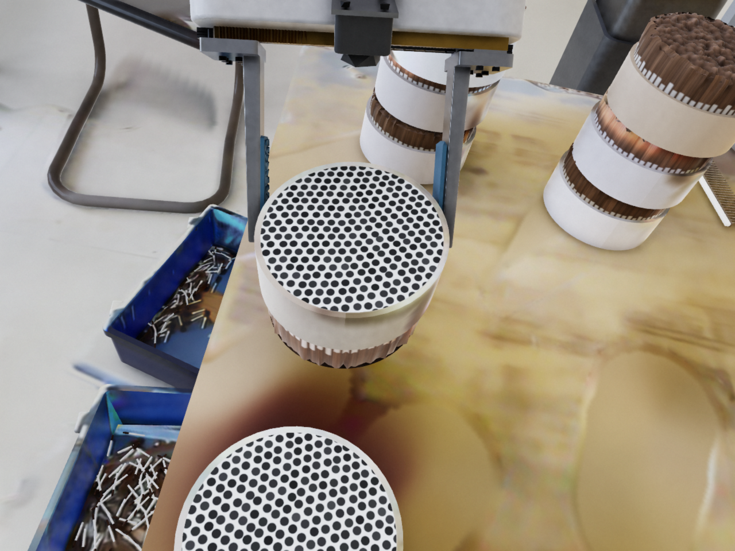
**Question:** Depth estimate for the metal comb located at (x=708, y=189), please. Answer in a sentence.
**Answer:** The depth of the metal comb located at (x=708, y=189) is 56.1 cm.

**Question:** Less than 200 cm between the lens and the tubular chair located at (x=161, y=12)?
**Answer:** yes

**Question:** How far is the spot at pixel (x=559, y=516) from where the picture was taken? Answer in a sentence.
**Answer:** The depth at the spot at pixel (x=559, y=516) is 34.1 cm.

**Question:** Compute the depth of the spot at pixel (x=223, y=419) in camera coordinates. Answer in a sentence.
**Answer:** The camera sees the spot at pixel (x=223, y=419) at a depth of 34.4 cm.

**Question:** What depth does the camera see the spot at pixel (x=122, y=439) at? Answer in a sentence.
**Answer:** The estimated depth of the spot at pixel (x=122, y=439) from the camera is 117.3 cm.

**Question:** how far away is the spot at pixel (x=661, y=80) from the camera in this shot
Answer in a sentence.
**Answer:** The depth at the spot at pixel (x=661, y=80) is 38.8 cm.

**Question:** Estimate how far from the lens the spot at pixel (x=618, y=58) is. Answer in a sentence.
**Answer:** From the viewpoint of this photo, the spot at pixel (x=618, y=58) is 79.2 cm away.

